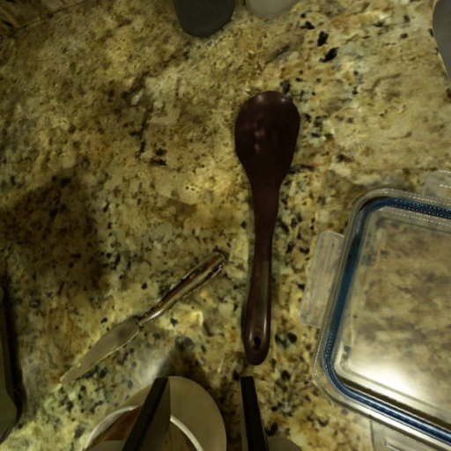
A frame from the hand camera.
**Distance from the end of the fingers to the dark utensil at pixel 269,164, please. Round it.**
19 centimetres.

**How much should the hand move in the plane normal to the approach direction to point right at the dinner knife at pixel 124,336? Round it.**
Left by 10 centimetres, then down by 3 centimetres.

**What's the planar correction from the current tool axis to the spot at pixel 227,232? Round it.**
Right by 1 centimetre, then up by 8 centimetres.

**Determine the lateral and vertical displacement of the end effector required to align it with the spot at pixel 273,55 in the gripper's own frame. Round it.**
Go 6 centimetres right and 28 centimetres up.

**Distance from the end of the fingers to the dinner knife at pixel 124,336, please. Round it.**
15 centimetres.

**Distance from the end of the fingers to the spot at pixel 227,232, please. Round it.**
13 centimetres.

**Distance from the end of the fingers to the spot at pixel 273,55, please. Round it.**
31 centimetres.

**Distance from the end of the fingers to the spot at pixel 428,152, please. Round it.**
25 centimetres.

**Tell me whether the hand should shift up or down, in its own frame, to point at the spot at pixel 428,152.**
You'd move up.

